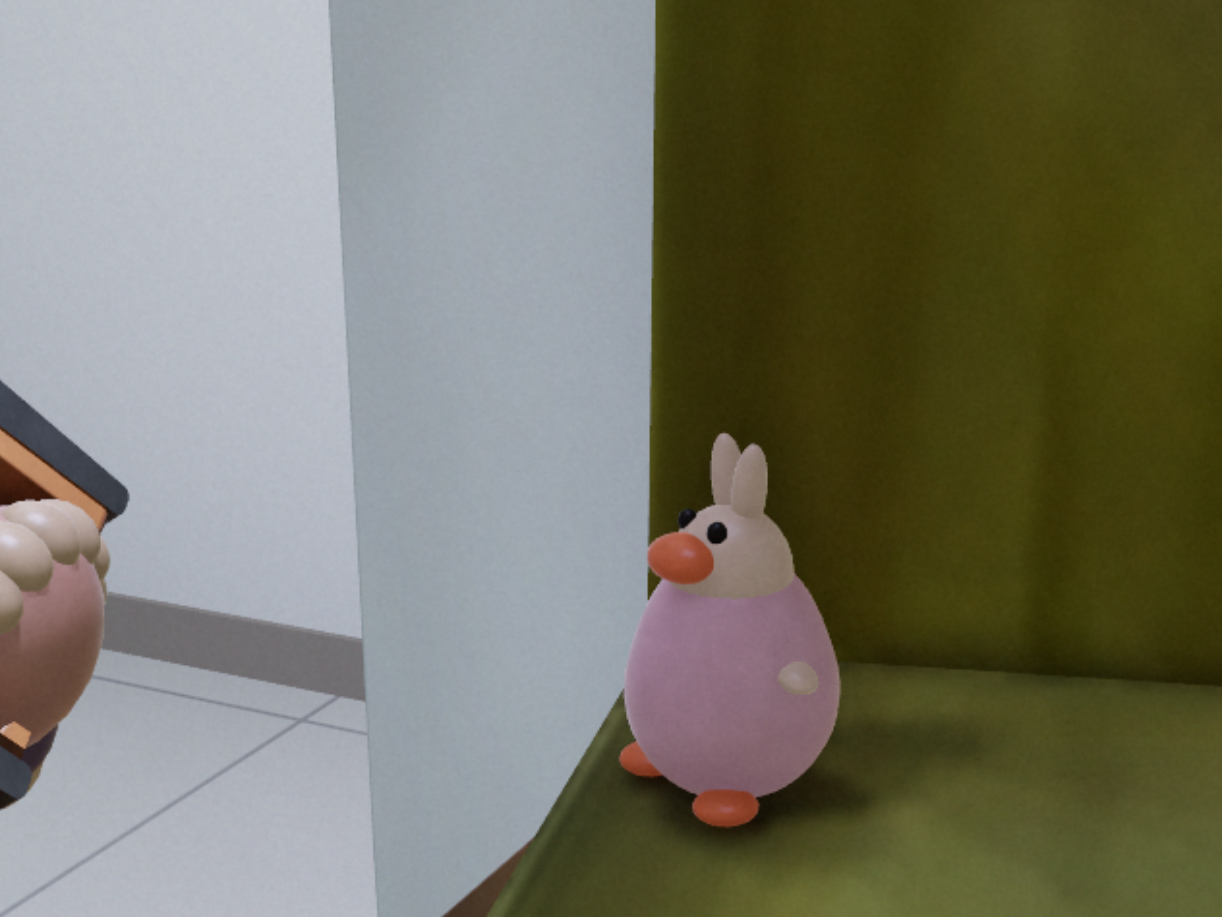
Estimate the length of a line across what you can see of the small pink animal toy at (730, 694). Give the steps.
Real size ~ 3.9 cm
Opposite edges: (706, 823), (764, 515)
Apparent size = sqrt((764 - 706)**2 + (823 - 515)**2) = 313 px
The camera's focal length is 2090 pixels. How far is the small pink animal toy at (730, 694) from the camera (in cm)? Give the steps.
Depth = focal length * real size / apparent size = 2090 * 3.9 / 313 = 26.0 cm
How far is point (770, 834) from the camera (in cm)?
26.1
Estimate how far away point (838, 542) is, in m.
0.31
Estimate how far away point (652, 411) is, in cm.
30.7
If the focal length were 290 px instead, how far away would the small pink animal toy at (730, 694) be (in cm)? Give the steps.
Depth = focal length * real size / apparent size = 290 * 3.9 / 313 = 3.6 cm
